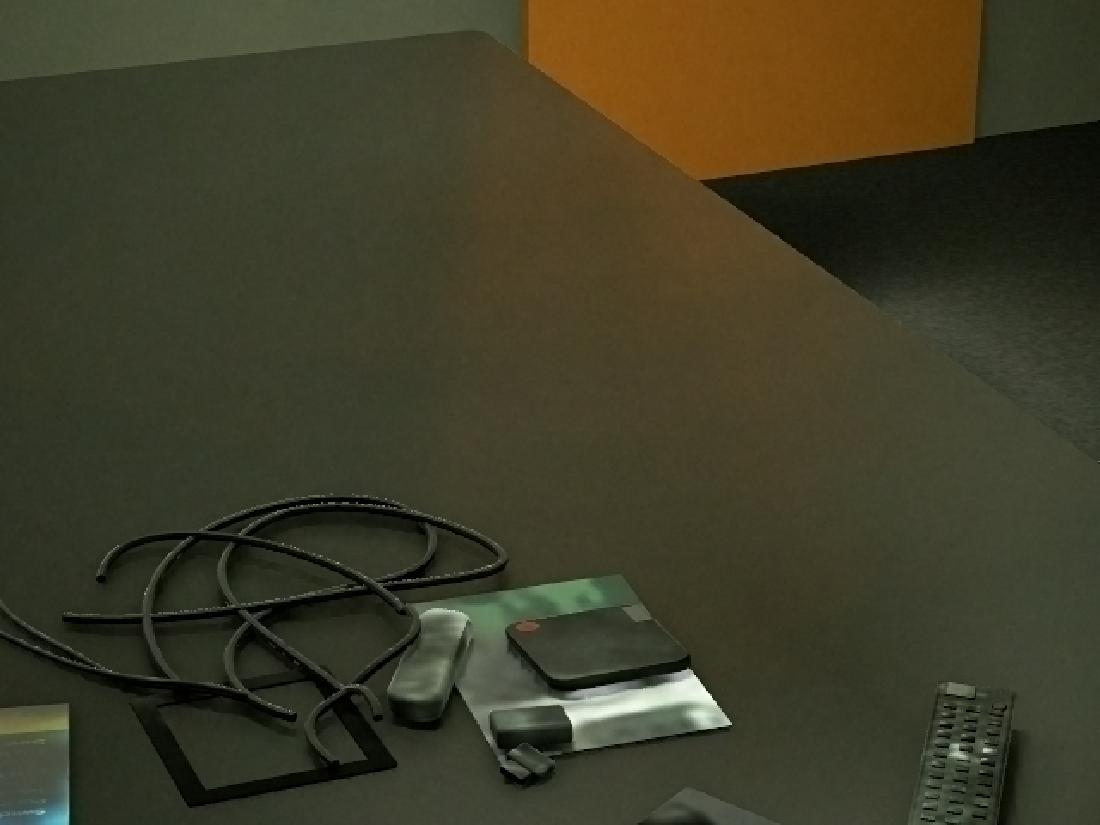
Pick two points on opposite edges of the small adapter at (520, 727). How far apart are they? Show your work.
Real span ≈ 4.4 cm
Endpoints: (490, 731), (570, 722)
Apparent span = √((570 − 490)² + (731 − 722)²) = 81 px
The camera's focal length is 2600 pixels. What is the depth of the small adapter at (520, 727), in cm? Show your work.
Depth = focal length × real span ÷ apparent span = 2600 × 4.4 ÷ 81 = 141.2 cm
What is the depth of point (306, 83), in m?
2.669
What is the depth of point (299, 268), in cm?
215.3
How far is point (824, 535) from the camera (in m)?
1.672
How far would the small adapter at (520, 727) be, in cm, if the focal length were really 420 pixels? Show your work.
Depth = focal length × real span ÷ apparent span = 420 × 4.4 ÷ 81 = 22.8 cm
